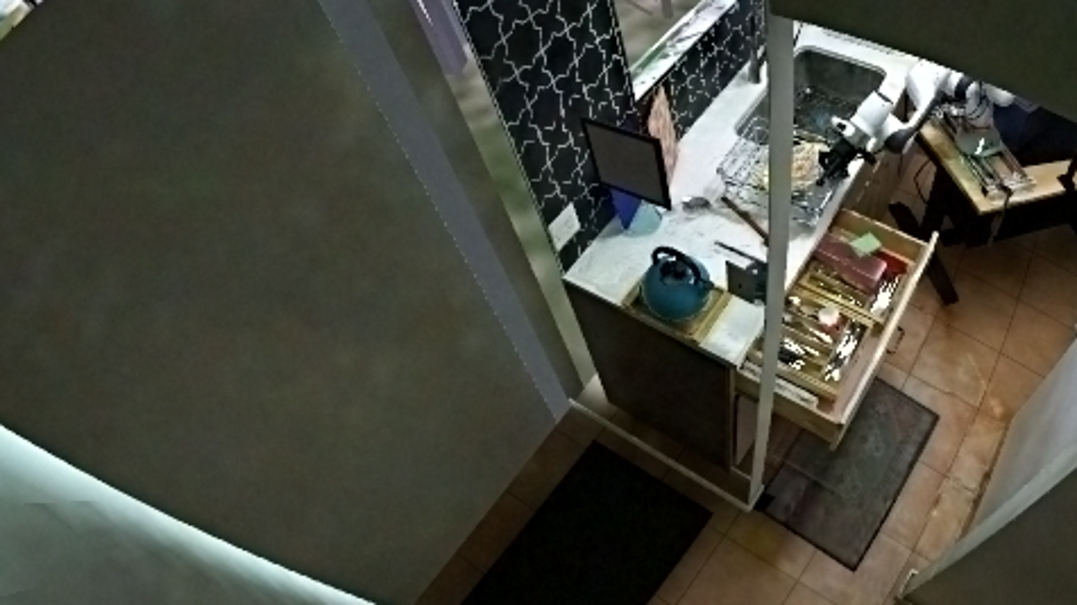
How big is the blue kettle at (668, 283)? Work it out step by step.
True span: about 20.0 cm
Opposite edges: (644, 275), (709, 297)
Span in pixels = sqrt((709 - 644)^2 + (297 - 275)^2) = 69 px
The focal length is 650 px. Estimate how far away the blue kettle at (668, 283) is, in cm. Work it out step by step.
Distance = focal length * true span / span in pixels = 650 * 20.0 / 69 = 188.4 cm
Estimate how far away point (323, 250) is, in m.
1.49
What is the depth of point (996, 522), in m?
1.30
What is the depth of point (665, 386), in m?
2.26
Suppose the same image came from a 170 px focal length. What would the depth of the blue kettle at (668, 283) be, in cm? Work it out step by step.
Distance = focal length * true span / span in pixels = 170 * 20.0 / 69 = 49.3 cm
